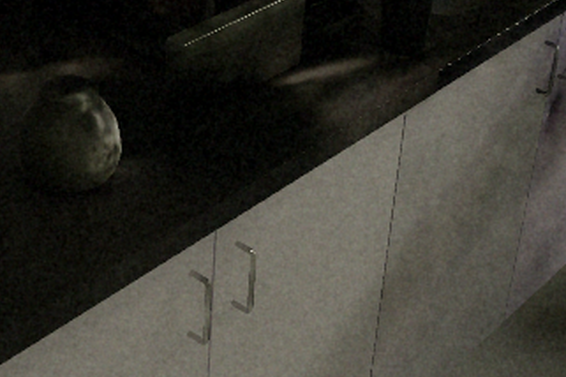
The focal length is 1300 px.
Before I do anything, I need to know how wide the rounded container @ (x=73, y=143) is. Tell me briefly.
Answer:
0.12 m or so.
